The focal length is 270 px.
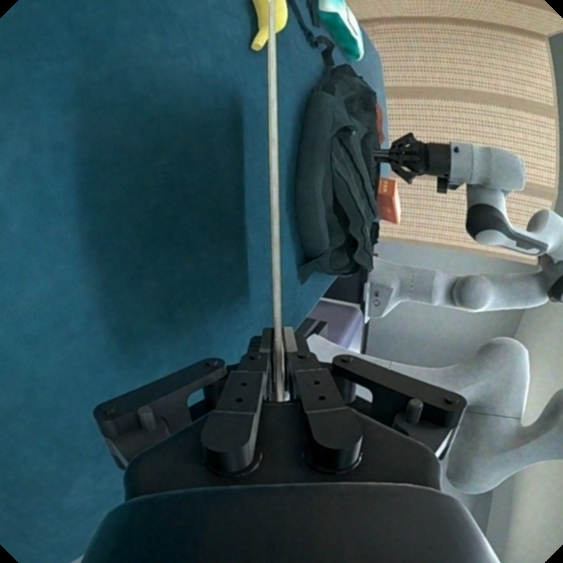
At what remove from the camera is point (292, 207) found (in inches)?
13.12

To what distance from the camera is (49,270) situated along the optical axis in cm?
10.8

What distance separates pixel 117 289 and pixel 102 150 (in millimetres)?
89

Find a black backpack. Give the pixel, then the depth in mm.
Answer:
(352, 179), 409 mm

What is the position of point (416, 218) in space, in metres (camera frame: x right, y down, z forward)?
(0.819, -0.379, 1.434)

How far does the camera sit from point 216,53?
0.171 m

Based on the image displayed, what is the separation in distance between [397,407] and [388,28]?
174.2 cm

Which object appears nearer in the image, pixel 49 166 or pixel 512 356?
pixel 49 166

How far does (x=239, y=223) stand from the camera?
0.817 feet

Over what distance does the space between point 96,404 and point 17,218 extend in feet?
0.422

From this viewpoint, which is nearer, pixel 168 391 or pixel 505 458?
pixel 168 391

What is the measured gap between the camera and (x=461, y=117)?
0.989 metres

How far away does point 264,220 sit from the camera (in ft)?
0.932

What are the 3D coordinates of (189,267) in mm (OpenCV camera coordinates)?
(-74, -11, 204)

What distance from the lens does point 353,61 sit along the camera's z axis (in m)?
0.488

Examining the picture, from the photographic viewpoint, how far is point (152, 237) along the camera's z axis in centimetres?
16.9

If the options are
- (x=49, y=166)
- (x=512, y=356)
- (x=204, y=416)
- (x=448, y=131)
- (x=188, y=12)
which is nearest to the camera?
(x=204, y=416)

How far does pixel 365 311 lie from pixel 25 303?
0.827 meters
